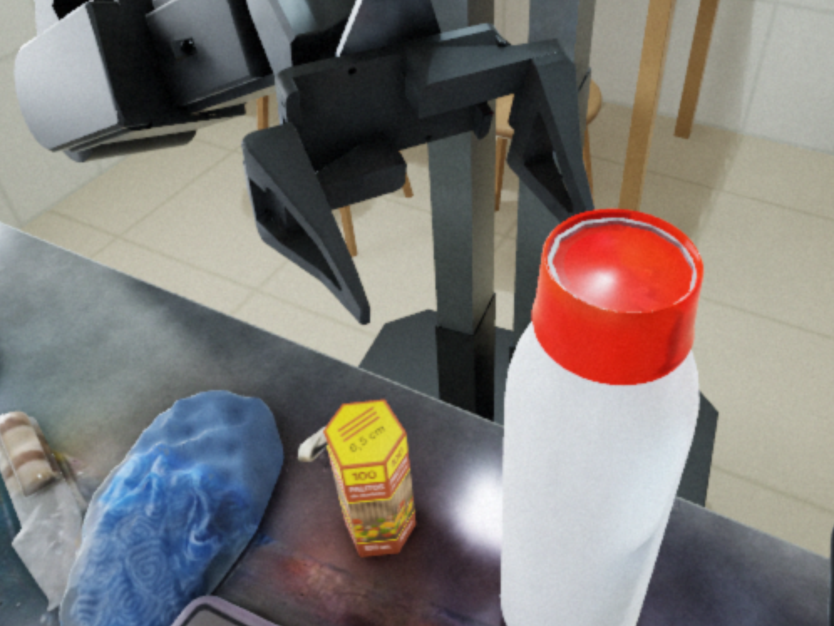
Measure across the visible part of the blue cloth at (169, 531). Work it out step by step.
Physical size ≈ 8.2 cm
Endpoints: (104, 481), (225, 575)
Size in the image = √((225 − 104)² + (575 − 481)²) = 153 px
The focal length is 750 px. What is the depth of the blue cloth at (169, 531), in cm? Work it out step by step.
Depth = focal length × physical size ÷ size in the image = 750 × 8.2 ÷ 153 = 40.2 cm
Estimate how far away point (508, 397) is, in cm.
25.5
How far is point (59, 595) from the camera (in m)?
0.364
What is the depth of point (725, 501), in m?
1.386
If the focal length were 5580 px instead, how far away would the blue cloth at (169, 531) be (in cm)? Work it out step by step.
Depth = focal length × physical size ÷ size in the image = 5580 × 8.2 ÷ 153 = 299.1 cm
